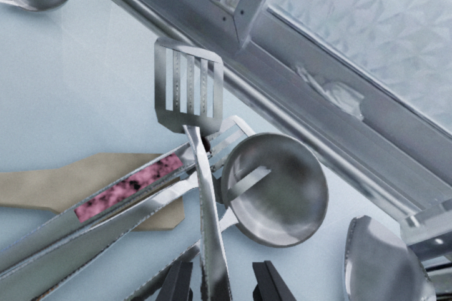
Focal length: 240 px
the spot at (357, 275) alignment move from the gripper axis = 13.1 cm to the right, then 3.9 cm down
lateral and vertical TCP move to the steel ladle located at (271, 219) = 5.2 cm to the right, then 1.1 cm up
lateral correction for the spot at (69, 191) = 11.4 cm to the left
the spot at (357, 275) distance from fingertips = 15.6 cm
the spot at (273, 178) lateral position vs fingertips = 5.8 cm to the right
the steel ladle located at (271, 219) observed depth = 24.1 cm
